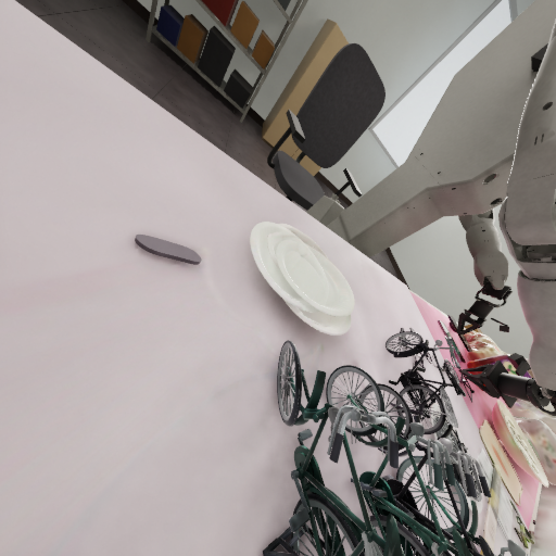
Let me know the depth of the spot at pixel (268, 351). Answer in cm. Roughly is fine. 21 cm
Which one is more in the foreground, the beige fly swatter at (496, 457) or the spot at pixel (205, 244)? The spot at pixel (205, 244)
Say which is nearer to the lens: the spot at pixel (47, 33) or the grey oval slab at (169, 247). The grey oval slab at (169, 247)
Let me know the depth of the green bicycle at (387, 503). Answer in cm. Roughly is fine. 16 cm
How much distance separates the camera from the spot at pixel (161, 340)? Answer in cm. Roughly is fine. 15 cm
